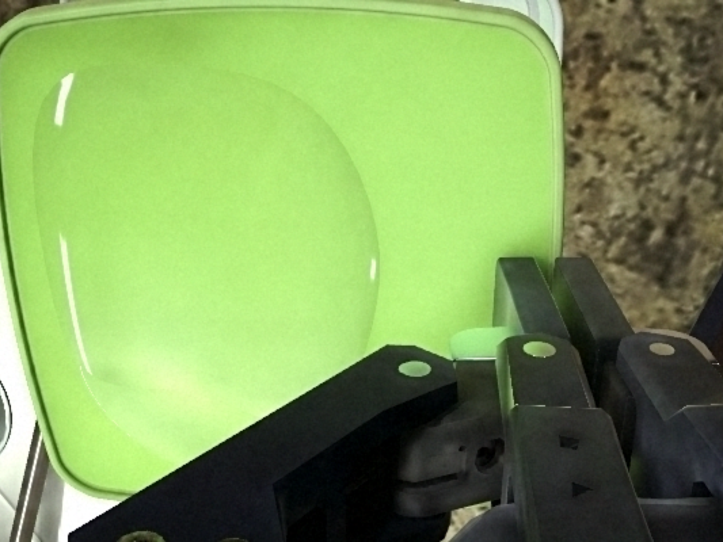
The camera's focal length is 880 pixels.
Question: Distance of the surface at (490, 198) from the lens?
Answer: 16.4 centimeters

Question: Checking: how far is the surface at (678, 423) from my camera right now?
Answer: 10.6 centimeters

Question: From the camera, how far is the surface at (289, 194)?
Answer: 16.3 centimeters

Question: I need the actual distance from the surface at (678, 423) to the surface at (564, 268), not the on-screen one.
Answer: 5.8 centimeters

Question: The surface at (289, 194) from the surface at (183, 329), distance?
Answer: 3.6 centimeters

Question: When you look at this picture and think about how far things are from the camera, which would you say is nearer, the surface at (722, 136) or the surface at (564, 268)?
Answer: The surface at (564, 268)

Question: How far do you reckon the surface at (722, 136) is from the surface at (490, 198)?
Answer: 18.0 centimeters

Question: I need to know if the surface at (183, 329) is closer than 40 centimeters to the camera. True or false?
Answer: True

